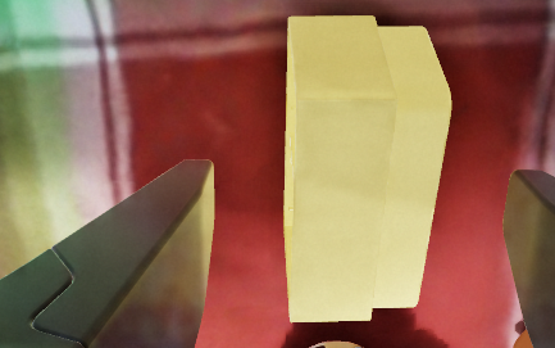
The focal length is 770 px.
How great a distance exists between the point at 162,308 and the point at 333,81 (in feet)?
0.124

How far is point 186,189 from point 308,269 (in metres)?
0.031

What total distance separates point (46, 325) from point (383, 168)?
0.183ft

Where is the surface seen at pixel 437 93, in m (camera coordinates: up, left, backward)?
(0.011, -0.021, -0.101)

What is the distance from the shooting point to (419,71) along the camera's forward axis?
0.344ft

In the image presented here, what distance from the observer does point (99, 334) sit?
0.064 m

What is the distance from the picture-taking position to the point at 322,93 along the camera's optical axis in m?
0.100

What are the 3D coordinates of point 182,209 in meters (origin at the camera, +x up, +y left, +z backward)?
(-0.004, 0.011, -0.089)

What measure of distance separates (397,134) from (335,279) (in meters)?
0.029

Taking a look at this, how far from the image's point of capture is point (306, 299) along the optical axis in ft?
0.407

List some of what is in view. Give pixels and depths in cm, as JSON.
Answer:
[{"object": "yellow block", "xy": [378, 135], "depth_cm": 10.3}]

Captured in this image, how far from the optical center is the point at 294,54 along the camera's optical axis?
107mm

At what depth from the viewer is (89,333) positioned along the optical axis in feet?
0.207

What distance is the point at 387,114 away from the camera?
10.1 cm

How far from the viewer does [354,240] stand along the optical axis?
0.116 m
